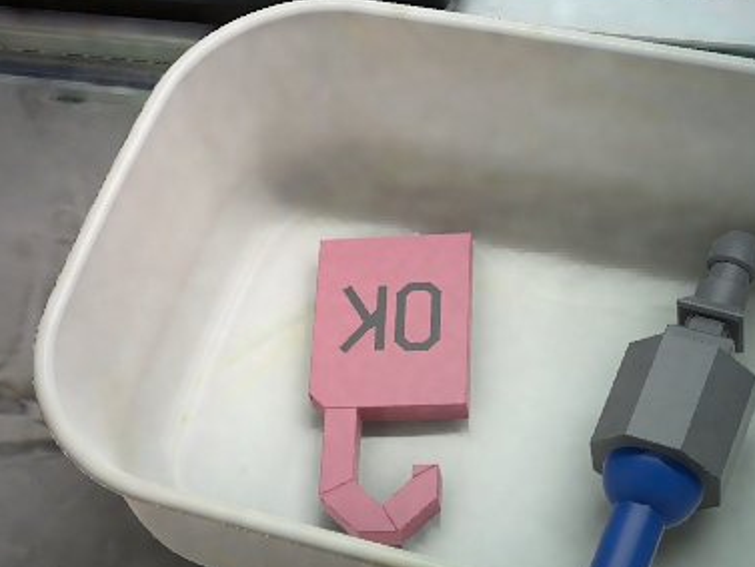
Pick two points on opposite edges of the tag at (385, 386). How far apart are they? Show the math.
Real span ≈ 4.5 cm
Endpoints: (308, 385), (470, 389)
Span in the image = sqrt((470 - 308)^2 + (389 - 385)^2) = 162 px
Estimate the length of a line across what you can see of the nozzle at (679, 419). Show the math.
Real span ≈ 3.5 cm
Endpoints: (609, 394), (742, 442)
Span in the image = sqrt((742 - 609)^2 + (442 - 394)^2) = 141 px
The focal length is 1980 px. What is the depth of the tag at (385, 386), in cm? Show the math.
Depth = focal length * real span / span in the image = 1980 * 4.5 / 162 = 55.0 cm
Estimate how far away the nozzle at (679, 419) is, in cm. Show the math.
Depth = focal length * real span / span in the image = 1980 * 3.5 / 141 = 49.1 cm
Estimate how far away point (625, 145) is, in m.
0.551
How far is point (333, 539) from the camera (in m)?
0.459
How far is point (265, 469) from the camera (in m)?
0.549
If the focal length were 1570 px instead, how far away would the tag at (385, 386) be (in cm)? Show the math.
Depth = focal length * real span / span in the image = 1570 * 4.5 / 162 = 43.6 cm
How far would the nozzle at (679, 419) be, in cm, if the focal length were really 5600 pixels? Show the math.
Depth = focal length * real span / span in the image = 5600 * 3.5 / 141 = 139.0 cm
